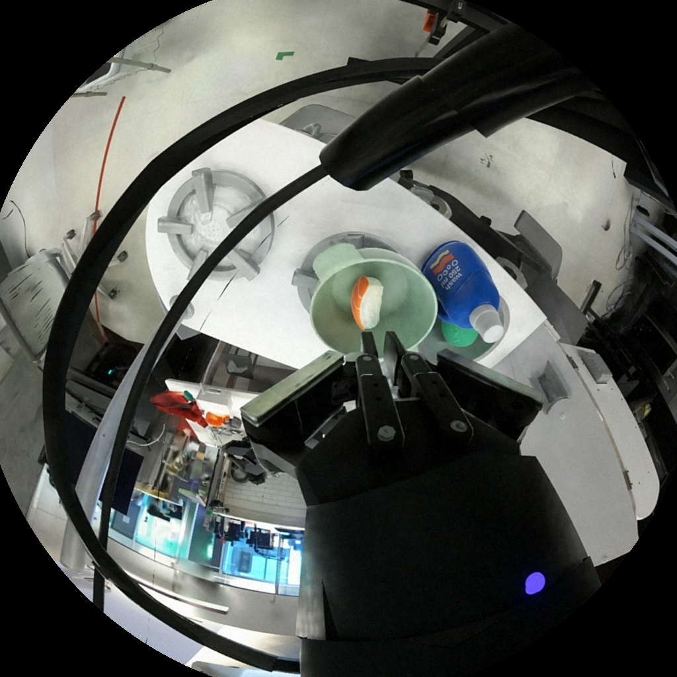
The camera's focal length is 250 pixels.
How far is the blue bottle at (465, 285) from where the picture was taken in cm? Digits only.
19.5
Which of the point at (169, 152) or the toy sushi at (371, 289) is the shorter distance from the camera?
point at (169, 152)
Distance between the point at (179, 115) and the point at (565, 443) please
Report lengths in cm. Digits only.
162.9
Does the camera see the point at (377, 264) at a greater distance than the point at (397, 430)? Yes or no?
Yes.
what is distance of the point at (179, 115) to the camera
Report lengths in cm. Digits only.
64.3
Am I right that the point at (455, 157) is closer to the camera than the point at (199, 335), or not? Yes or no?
Yes.
